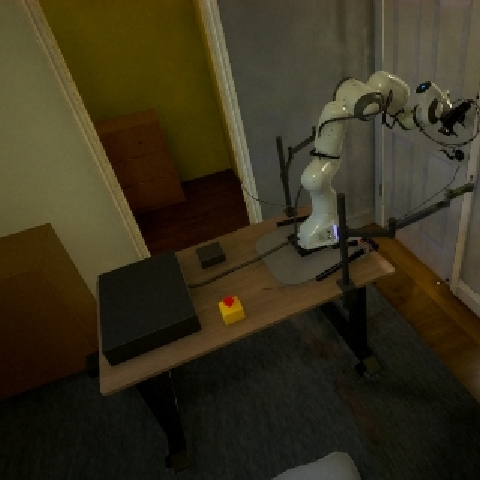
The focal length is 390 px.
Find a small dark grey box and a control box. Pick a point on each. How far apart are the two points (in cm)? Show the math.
Small dark grey box: at (213, 251), depth ≈ 184.5 cm
Control box: at (135, 323), depth ≈ 148.0 cm
Offset across the image ≈ 34.8 cm
Depth offset = 184.5 - 148.0 = 36.5 cm
Distance = sqrt(offset across the image^2 + depth offset^2) = sqrt(34.8^2 + 36.5^2) = 50.4 cm
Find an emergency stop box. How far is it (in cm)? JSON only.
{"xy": [230, 306], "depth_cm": 152.3}
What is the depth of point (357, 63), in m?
2.472
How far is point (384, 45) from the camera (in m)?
2.364
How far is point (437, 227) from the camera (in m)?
2.458
